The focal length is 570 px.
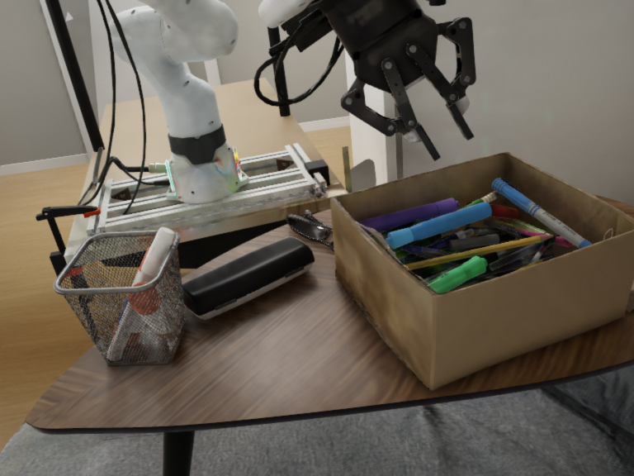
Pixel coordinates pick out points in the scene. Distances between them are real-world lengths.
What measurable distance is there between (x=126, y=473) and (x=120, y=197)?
0.620m

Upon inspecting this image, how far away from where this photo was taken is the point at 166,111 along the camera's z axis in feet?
3.731

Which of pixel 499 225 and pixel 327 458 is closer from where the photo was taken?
pixel 499 225

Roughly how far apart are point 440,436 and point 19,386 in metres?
1.561

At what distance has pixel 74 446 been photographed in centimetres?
111.3

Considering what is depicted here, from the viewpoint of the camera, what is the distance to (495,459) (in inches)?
38.01

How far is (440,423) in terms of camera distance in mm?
1057

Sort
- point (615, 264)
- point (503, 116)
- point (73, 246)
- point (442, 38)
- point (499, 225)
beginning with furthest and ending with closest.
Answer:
point (503, 116), point (442, 38), point (73, 246), point (499, 225), point (615, 264)

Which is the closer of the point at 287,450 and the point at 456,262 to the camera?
the point at 456,262

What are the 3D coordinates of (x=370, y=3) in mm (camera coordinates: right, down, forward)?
(44, -195, 473)

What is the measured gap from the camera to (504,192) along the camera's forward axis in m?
0.619

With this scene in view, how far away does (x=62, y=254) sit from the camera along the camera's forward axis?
4.045ft

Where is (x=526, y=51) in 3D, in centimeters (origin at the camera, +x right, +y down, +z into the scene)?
(71.5, -63.6, 193.6)

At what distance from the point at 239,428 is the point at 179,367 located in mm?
589

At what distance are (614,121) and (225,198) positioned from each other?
1589 mm

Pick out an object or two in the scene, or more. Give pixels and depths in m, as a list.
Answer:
- yellow pencil (501, 248): 0.580 m
- purple marker (376, 222): 0.621 m
- black case (238, 275): 0.624 m
- blue highlighter (441, 226): 0.598 m

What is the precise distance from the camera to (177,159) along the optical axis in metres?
1.184

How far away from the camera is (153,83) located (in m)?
1.111
